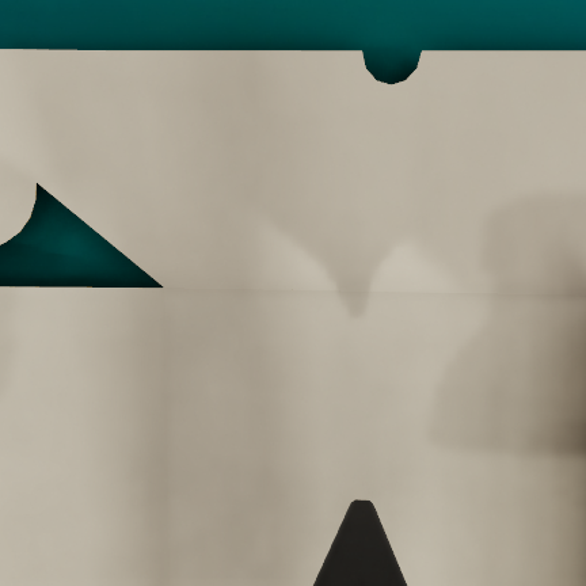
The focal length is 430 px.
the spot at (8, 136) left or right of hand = Left.
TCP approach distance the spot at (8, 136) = 4.7 cm.
